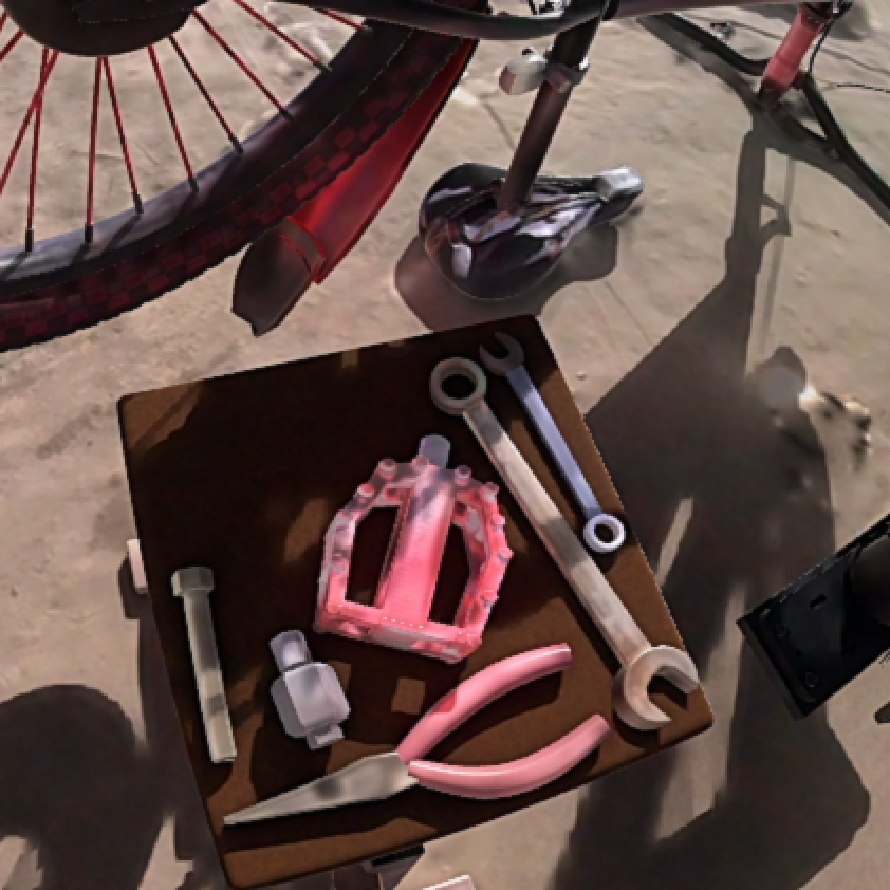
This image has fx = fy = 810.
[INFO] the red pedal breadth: 73 millimetres
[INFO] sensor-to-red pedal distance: 300 millimetres
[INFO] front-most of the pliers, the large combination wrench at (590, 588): The pliers
